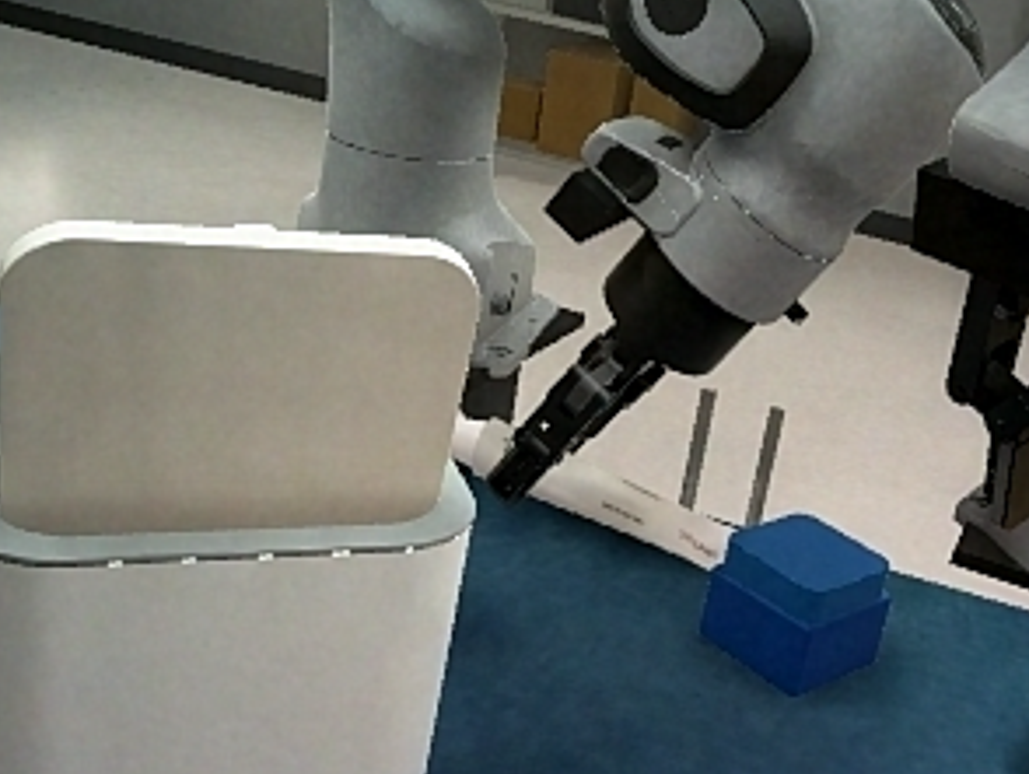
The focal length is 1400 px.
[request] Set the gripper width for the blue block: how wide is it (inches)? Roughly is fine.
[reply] 4 in
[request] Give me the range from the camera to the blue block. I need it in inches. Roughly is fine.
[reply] 25 in
